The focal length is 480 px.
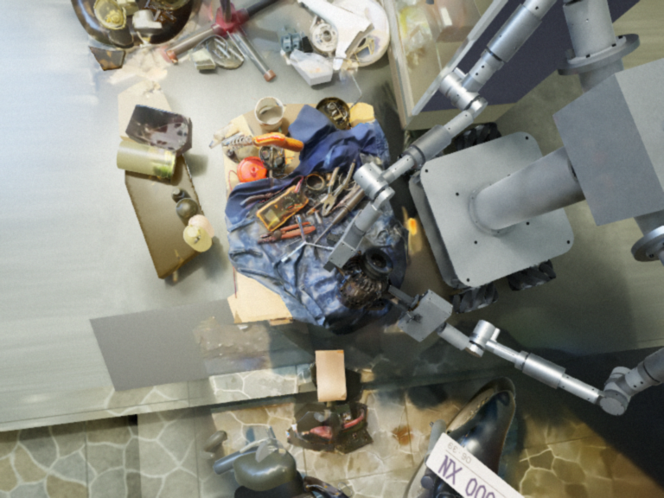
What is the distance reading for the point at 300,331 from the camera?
1887mm

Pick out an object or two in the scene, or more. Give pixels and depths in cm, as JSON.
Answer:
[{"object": "grey mat", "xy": [152, 350], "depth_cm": 179.9}, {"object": "dark angular machine", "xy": [346, 416], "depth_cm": 191.5}, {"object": "cross shaped stand", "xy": [226, 15], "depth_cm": 190.2}, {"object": "white fan housing", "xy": [367, 28], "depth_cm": 193.7}, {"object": "blue cloth", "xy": [316, 126], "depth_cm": 143.3}]

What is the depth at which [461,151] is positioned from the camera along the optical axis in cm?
177.6

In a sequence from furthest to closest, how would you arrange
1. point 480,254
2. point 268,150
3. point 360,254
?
point 480,254, point 268,150, point 360,254

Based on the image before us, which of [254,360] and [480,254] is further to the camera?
[254,360]

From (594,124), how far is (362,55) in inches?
47.28

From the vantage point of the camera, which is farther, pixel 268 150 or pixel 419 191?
pixel 419 191

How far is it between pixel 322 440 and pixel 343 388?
0.214 m

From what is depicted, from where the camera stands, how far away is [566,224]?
1.801 metres

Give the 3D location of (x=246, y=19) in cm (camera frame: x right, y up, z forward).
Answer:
(-35.6, 96.1, 201.6)

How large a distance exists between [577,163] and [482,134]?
793 mm

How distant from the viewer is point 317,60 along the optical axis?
6.459 feet

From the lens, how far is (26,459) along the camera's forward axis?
178.2 centimetres

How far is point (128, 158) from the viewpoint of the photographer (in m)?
1.709

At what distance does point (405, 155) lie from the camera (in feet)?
3.939

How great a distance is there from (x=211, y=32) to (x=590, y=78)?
58.16 inches

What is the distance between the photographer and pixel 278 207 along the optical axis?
1.445m

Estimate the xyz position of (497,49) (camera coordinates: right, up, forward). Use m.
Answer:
(0.400, 0.481, 1.164)
